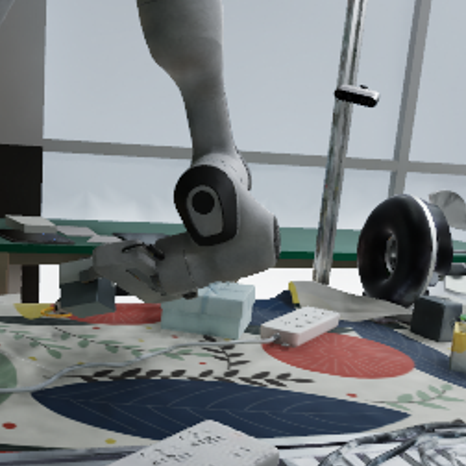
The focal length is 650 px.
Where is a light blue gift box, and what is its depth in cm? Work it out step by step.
Position in the image: (204, 322)
Endpoints: (161, 325), (249, 323)
Apparent span = √((249 - 161)² + (325 - 323)²) = 88 px
True span ≈ 16.5 cm
Depth = focal length × true span / apparent span = 650 × 16.5 / 88 = 121.9 cm
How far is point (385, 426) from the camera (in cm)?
81.2
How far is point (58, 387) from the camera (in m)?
0.87
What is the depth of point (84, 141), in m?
2.53
